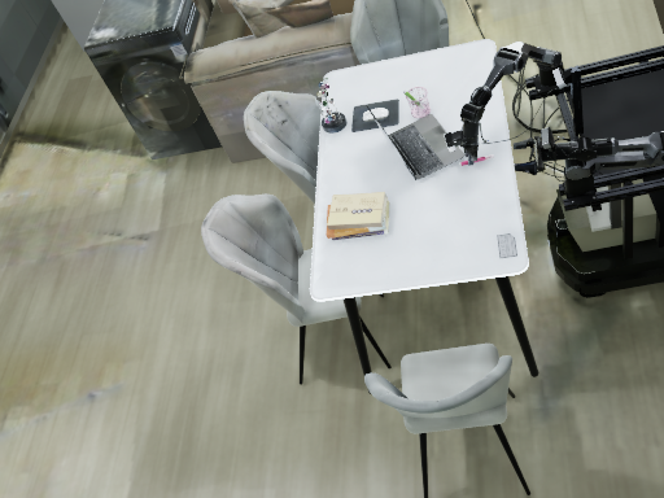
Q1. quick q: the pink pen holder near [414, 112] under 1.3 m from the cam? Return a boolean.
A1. False

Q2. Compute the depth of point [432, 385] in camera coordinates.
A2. 2.73 m

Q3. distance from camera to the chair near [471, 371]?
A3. 2.72 m

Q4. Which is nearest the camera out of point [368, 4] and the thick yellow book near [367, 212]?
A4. The thick yellow book near [367, 212]

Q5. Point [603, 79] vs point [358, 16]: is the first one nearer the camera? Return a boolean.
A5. True

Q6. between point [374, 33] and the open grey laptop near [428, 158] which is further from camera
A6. Point [374, 33]

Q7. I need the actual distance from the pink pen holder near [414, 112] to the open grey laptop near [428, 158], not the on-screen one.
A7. 0.26 m

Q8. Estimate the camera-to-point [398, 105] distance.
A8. 3.24 m

